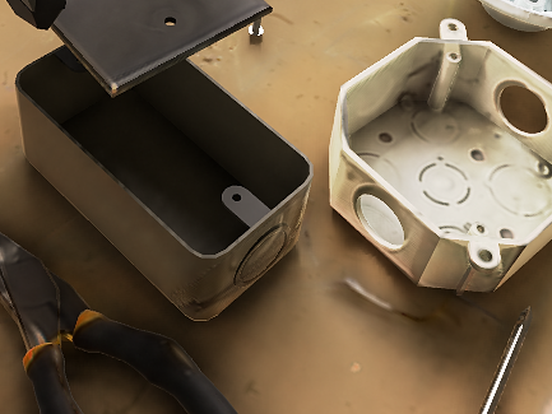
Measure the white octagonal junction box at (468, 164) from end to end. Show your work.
Real size: about 9.2 cm
Opposite edges: (366, 69), (549, 240)
Size in the image = sqrt((549 - 366)^2 + (240 - 69)^2) = 250 px
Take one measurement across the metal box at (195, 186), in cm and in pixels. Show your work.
Real size: about 11.1 cm
Opposite edges: (56, 49), (274, 264)
Size in the image = sqrt((274 - 56)^2 + (264 - 49)^2) = 306 px
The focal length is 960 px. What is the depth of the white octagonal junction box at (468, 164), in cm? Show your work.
Depth = focal length * real size / size in the image = 960 * 9.2 / 250 = 35.3 cm
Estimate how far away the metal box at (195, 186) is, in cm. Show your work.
Depth = focal length * real size / size in the image = 960 * 11.1 / 306 = 34.8 cm
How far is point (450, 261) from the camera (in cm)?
33.7
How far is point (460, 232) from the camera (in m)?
0.368
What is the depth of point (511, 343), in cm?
33.2
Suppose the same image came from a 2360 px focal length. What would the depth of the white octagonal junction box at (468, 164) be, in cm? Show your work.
Depth = focal length * real size / size in the image = 2360 * 9.2 / 250 = 86.8 cm
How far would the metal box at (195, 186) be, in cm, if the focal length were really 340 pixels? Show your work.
Depth = focal length * real size / size in the image = 340 * 11.1 / 306 = 12.3 cm
